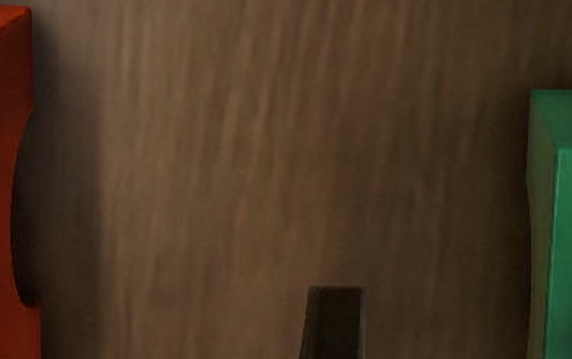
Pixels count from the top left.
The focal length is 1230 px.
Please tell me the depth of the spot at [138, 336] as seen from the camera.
19.1 centimeters
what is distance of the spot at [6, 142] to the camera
16.7 centimeters
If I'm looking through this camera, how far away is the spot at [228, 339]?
19.0 centimeters
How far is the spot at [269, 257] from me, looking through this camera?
18.5 centimeters
